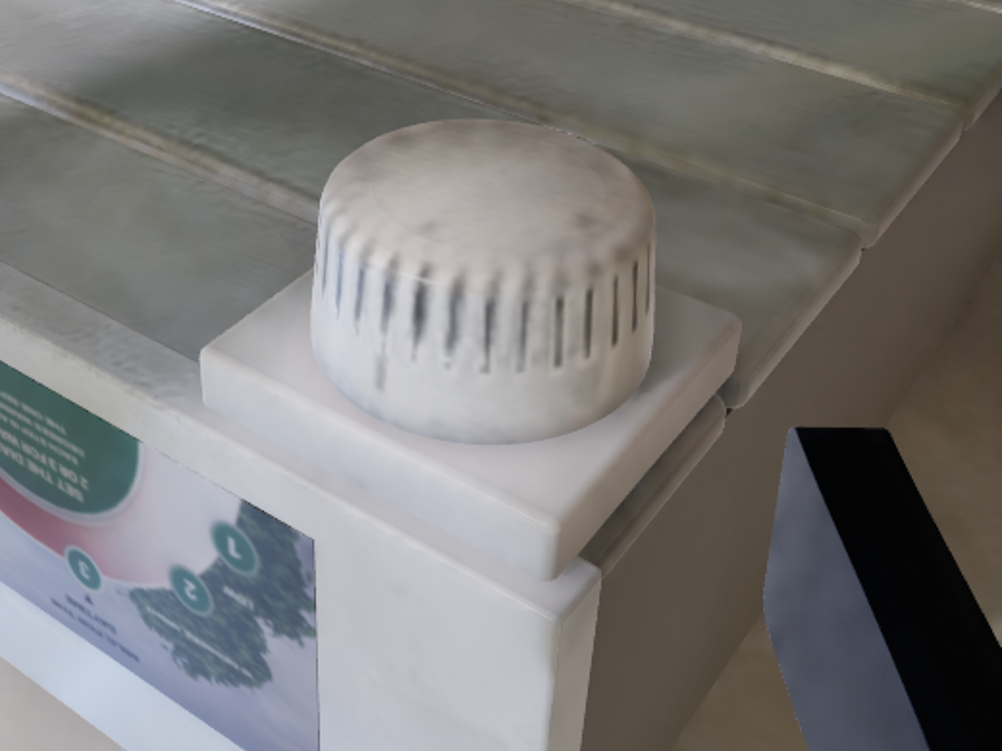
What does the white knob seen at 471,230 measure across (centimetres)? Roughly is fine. 6 centimeters.
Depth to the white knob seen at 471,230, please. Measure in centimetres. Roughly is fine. 23 centimeters.
